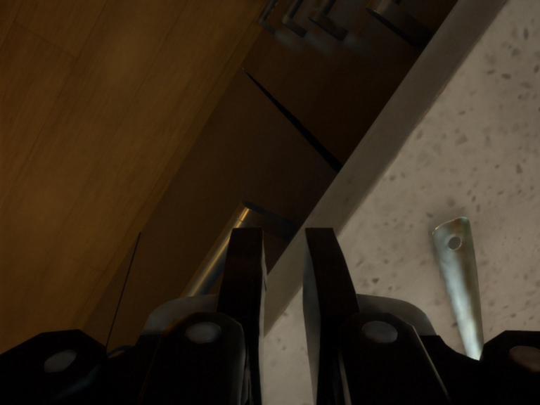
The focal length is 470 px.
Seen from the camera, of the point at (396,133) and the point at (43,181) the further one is the point at (43,181).
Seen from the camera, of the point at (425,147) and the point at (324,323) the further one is the point at (425,147).
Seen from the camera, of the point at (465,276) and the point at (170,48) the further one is the point at (170,48).
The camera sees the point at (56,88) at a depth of 100 cm.
